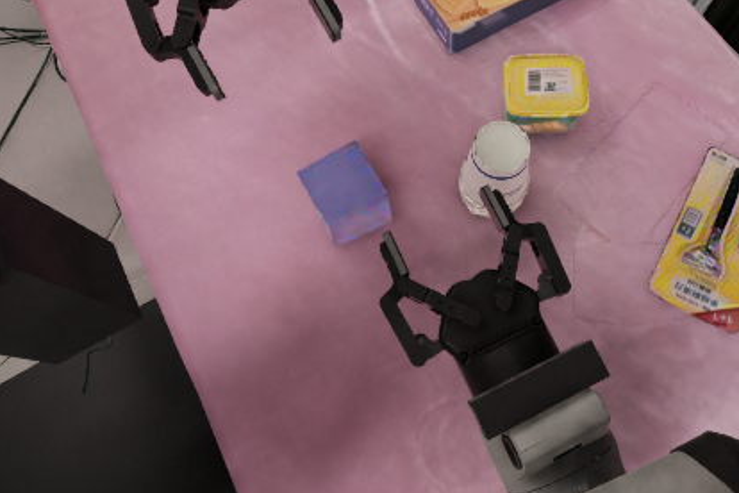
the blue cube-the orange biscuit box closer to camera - The blue cube
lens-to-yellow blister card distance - 28 inches
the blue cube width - 3 inches
